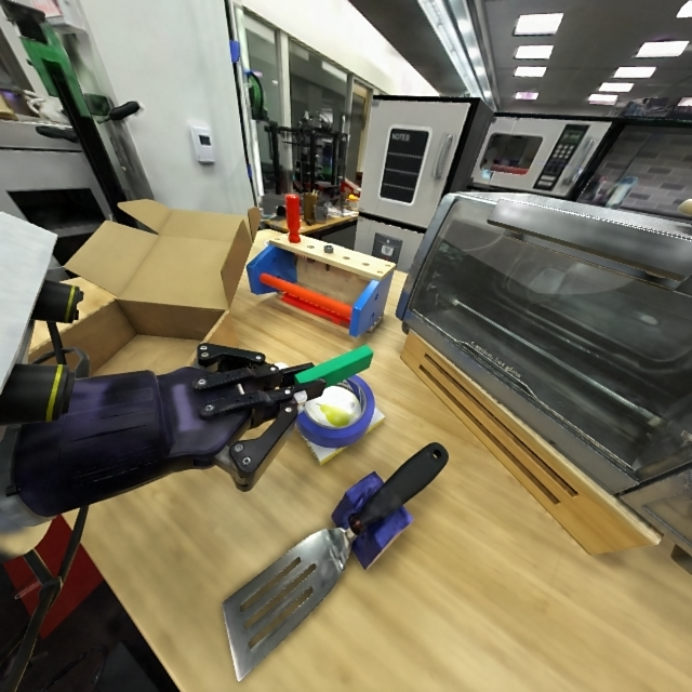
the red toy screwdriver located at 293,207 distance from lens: 16.1 inches
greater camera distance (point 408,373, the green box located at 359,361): point 408,373
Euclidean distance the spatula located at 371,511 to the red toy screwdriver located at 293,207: 18.2 inches
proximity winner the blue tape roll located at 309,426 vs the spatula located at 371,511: the spatula
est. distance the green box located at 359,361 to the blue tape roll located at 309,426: 3.6 inches
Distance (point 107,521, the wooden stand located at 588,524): 17.8 inches
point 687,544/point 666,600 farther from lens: point 666,600
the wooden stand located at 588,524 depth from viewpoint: 8.6 inches
